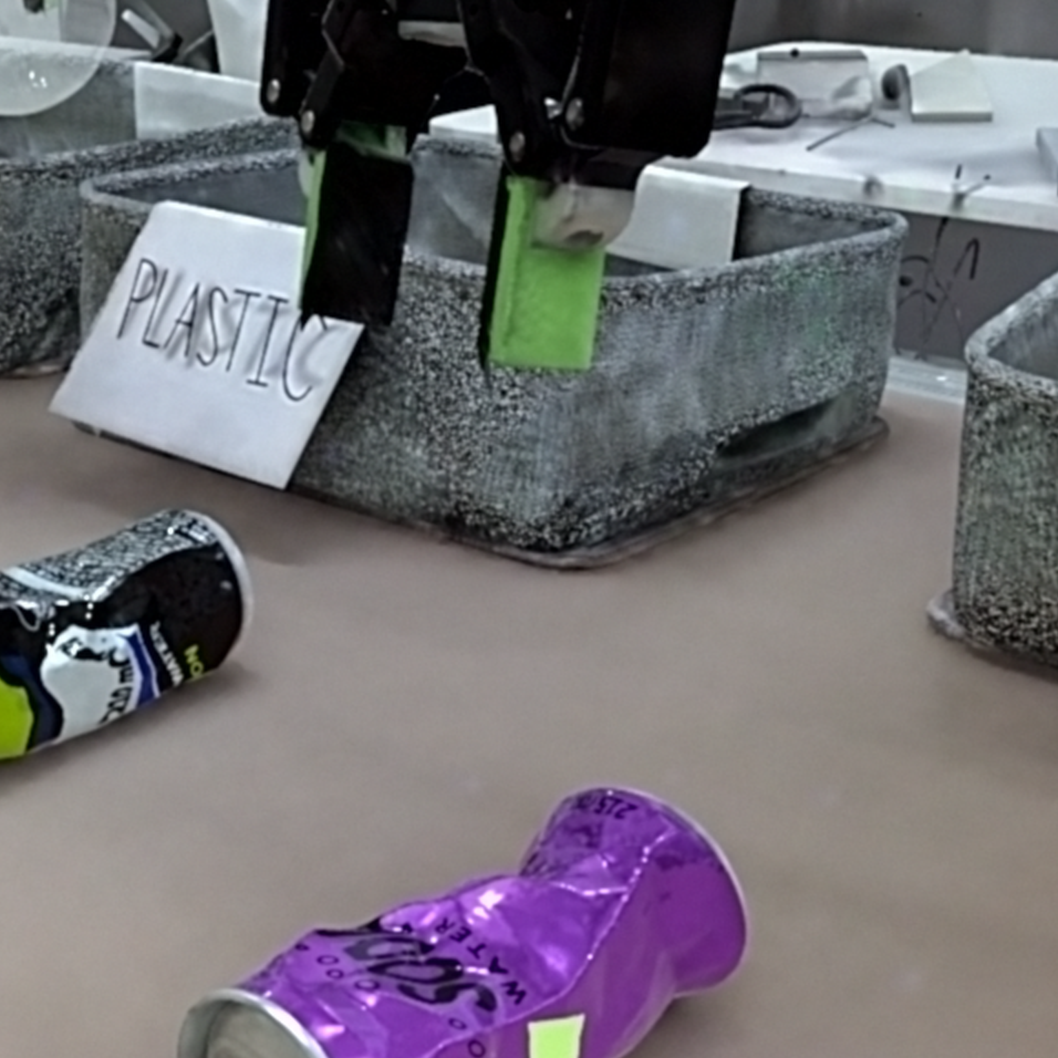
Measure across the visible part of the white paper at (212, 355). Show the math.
Actual span ≈ 9.5 cm
Endpoints: (165, 450), (277, 226)
Apparent span = √((277 - 165)² + (450 - 226)²) = 250 px
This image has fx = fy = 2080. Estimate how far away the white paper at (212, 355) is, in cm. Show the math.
Depth = focal length × actual span / apparent span = 2080 × 9.5 / 250 = 79.0 cm
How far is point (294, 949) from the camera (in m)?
0.405
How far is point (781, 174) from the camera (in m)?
1.537
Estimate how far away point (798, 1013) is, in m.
0.468
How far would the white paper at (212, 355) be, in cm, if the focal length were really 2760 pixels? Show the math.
Depth = focal length × actual span / apparent span = 2760 × 9.5 / 250 = 104.9 cm
